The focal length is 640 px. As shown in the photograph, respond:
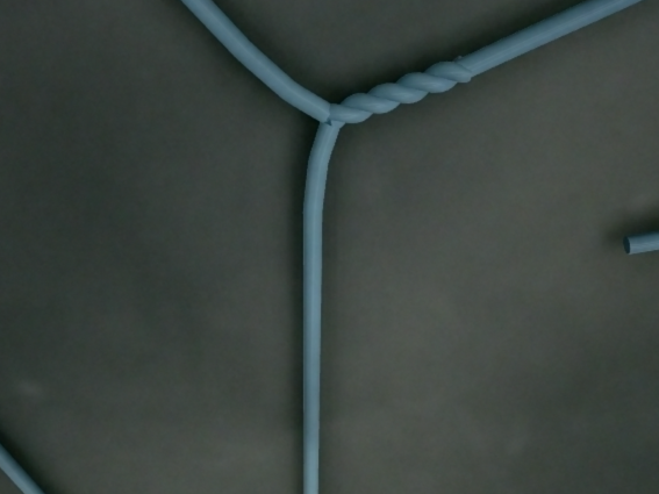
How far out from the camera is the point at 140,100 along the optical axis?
12.2 cm

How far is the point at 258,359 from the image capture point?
15.4 centimetres

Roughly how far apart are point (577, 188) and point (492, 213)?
17mm

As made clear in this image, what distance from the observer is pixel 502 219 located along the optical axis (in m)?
0.135

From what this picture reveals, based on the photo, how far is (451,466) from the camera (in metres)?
0.173

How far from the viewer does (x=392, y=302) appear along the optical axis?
145mm

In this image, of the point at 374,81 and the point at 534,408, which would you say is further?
the point at 534,408

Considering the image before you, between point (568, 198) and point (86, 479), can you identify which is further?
point (86, 479)

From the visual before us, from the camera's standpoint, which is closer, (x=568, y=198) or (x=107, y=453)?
(x=568, y=198)

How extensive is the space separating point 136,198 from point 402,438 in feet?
0.302

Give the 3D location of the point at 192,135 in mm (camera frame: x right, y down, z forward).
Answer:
(-27, -22, 125)

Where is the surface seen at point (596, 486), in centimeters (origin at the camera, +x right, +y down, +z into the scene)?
(7.4, 6.7, 17.7)

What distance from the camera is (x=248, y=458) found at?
0.562 feet

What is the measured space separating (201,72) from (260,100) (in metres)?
0.012

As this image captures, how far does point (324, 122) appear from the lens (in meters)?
0.117

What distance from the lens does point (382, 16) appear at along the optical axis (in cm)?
11.4
